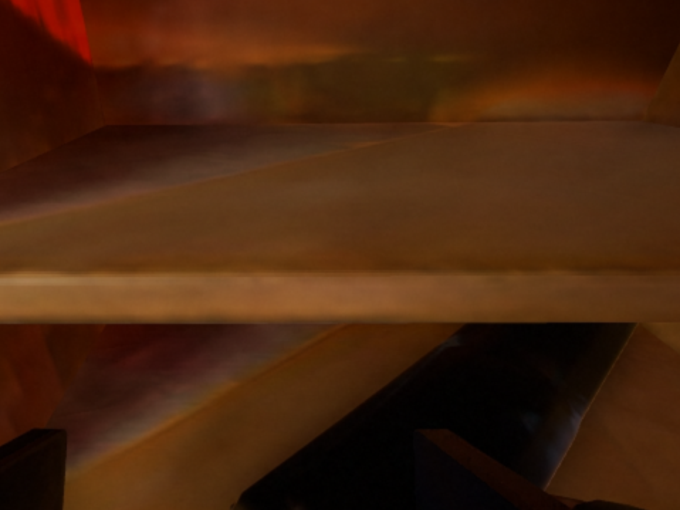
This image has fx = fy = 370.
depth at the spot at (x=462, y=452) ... 75 millimeters
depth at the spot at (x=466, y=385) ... 125 millimeters
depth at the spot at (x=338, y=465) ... 93 millimeters
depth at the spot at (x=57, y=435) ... 67 millimeters
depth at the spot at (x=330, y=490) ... 87 millimeters
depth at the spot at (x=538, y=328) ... 168 millimeters
